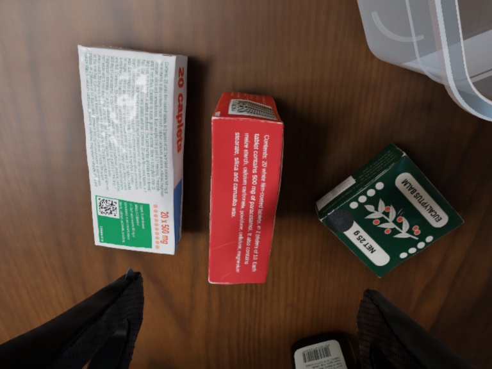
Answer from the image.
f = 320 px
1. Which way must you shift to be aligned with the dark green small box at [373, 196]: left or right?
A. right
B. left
A.
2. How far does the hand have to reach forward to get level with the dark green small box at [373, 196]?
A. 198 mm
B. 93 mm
B.
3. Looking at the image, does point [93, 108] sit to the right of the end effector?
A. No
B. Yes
A.
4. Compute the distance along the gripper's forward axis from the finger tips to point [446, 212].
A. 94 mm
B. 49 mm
A.
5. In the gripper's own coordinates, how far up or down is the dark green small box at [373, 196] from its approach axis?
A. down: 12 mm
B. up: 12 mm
A.
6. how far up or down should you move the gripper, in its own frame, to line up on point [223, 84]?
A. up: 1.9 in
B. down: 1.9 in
A.
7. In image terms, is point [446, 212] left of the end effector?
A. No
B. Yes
A.
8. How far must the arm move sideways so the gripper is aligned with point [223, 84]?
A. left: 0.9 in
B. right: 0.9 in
A.
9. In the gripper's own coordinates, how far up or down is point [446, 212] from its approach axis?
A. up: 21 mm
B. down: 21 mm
B.
